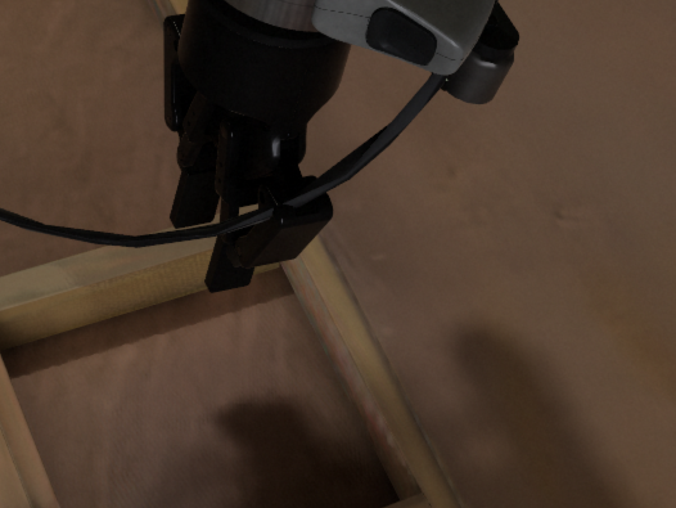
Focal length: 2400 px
If you measured straight from pixel (x=504, y=55) to pixel (x=147, y=102) with a ruler, what would you get in cm? Tell me briefly.
I'd say 36 centimeters.
I'm checking: pixel (x=188, y=480) further than 220 centimeters from the camera? Return a boolean.
False
how far pixel (x=9, y=17) from pixel (x=456, y=385)
I need it in cm. Tell me briefly.
About 38 centimeters, straight-line.
What is the distance between the camera and pixel (x=456, y=385) in cm? Tell me briefly.
Roughly 119 centimeters from the viewpoint.
Let me know the depth of pixel (x=504, y=55). I need it in cm. Tell me briefly.
Depth: 105 centimeters.
Estimate the distance between the camera and pixel (x=9, y=17). I need it in cm. Tell me briefly.
Roughly 139 centimeters.
Measure how far pixel (x=188, y=480) and pixel (x=594, y=118) are from each other. I need it in cm. Tell me briefly.
It's about 31 centimeters.
Which of these is closer to the viewer: pixel (x=147, y=102) or pixel (x=541, y=446)? Tell me briefly.
The nearer one is pixel (x=541, y=446).
